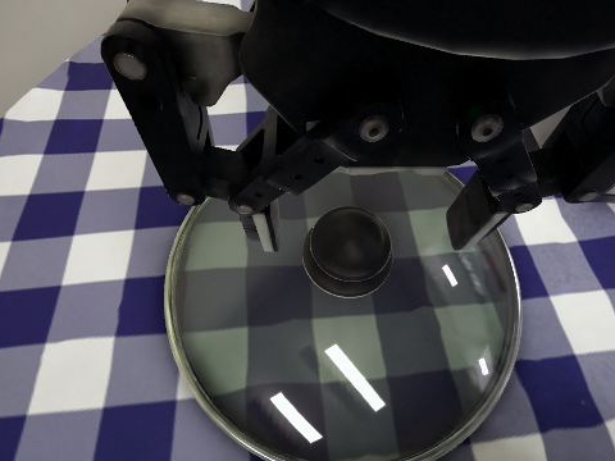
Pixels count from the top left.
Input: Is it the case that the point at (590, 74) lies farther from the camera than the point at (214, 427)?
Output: no
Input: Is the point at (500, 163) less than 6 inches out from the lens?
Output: yes
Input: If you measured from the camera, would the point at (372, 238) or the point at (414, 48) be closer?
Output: point at (414, 48)
